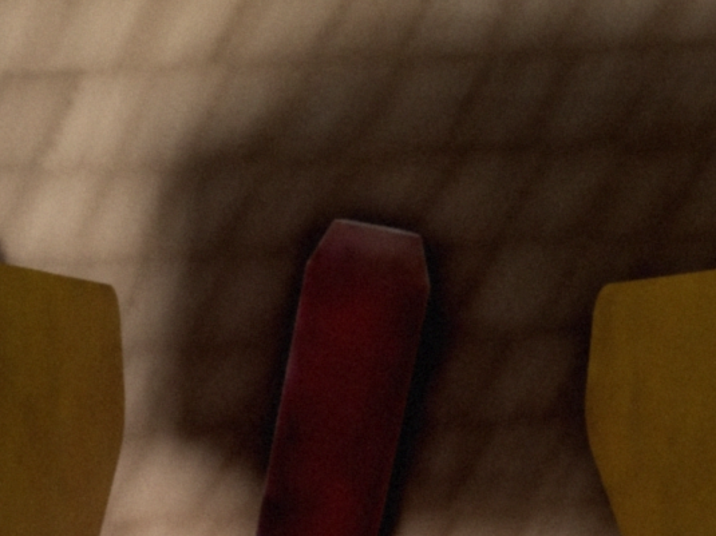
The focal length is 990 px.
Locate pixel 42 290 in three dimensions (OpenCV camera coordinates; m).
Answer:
(-0.021, 0.002, 0.065)

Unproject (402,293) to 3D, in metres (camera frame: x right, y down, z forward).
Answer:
(0.004, 0.003, 0.100)

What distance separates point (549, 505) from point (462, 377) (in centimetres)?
1.8

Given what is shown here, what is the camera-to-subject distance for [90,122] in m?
0.103

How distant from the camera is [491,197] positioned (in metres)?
0.106

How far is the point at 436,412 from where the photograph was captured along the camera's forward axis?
0.111 metres

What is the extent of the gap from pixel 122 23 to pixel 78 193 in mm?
18

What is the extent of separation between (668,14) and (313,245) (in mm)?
44

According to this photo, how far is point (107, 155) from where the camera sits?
104 millimetres

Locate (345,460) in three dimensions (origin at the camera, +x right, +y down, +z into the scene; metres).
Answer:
(-0.001, 0.020, 0.103)

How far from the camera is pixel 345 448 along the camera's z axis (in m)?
0.102

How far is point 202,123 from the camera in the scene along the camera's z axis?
0.340 ft

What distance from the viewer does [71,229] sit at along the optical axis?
0.105 metres

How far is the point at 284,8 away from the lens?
0.335 feet

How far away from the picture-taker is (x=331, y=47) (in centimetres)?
10.3

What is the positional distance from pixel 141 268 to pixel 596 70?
5.2 centimetres
